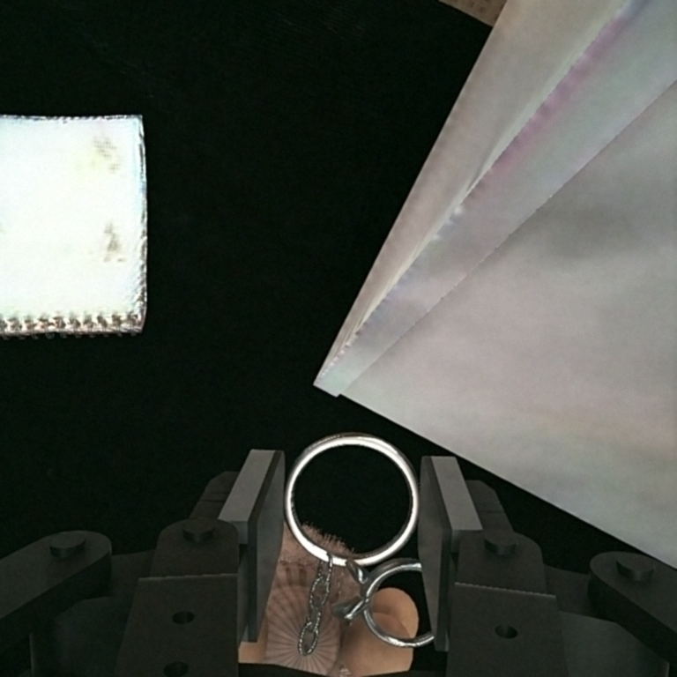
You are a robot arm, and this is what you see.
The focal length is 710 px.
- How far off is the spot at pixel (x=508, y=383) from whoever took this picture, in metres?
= 0.294
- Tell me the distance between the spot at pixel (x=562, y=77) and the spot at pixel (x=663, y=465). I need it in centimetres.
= 21.3
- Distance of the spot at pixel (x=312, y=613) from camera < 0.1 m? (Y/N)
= N
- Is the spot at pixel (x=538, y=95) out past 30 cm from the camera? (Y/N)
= N
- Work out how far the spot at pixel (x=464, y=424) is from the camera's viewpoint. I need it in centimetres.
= 37.2
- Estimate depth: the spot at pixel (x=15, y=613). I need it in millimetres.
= 89
